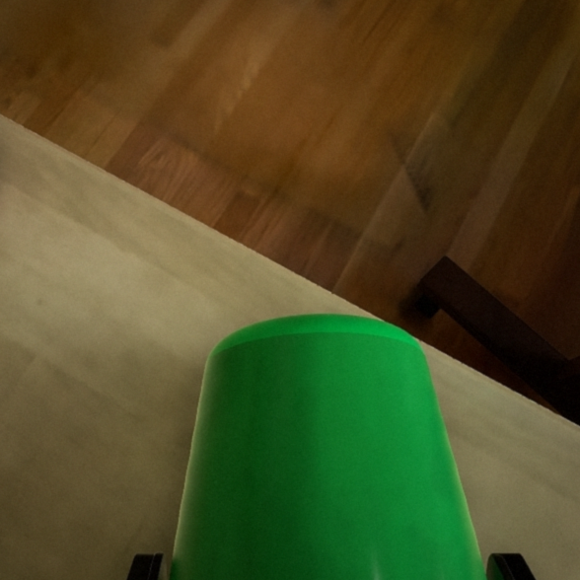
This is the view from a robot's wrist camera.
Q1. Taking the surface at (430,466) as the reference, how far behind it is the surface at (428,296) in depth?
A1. 94.3 centimetres

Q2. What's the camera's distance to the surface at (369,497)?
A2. 10.6 centimetres

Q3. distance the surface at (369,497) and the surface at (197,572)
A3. 3.6 centimetres

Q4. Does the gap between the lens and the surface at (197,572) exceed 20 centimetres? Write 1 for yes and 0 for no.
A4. 0

